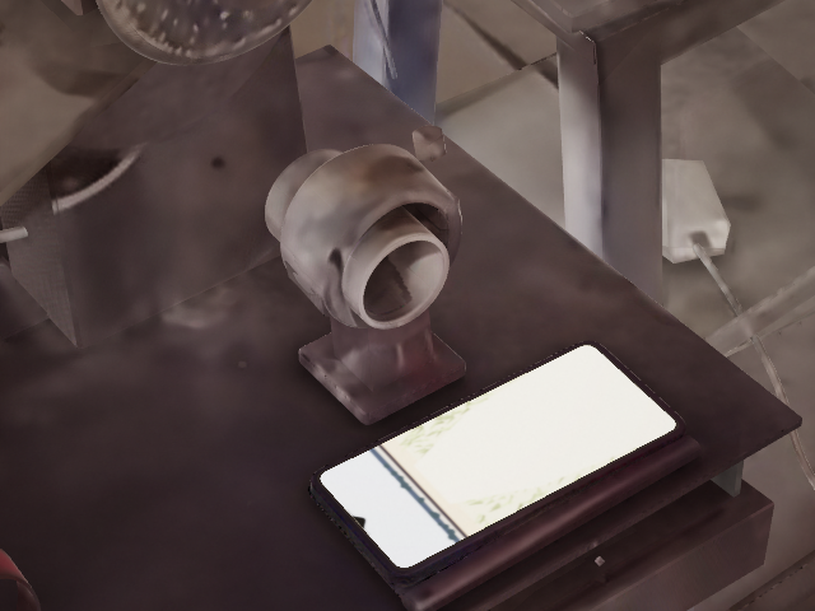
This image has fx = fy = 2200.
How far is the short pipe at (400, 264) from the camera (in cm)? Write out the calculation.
Real size ≈ 4.9 cm
Endpoints: (354, 311), (431, 234)
Apparent size = √((431 - 354)² + (311 - 234)²) = 109 px
Distance from the camera = focal length · real size / apparent size = 2200 · 4.9 / 109 = 98.9 cm
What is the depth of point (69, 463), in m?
1.005
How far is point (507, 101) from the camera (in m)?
1.787
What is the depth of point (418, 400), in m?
1.037
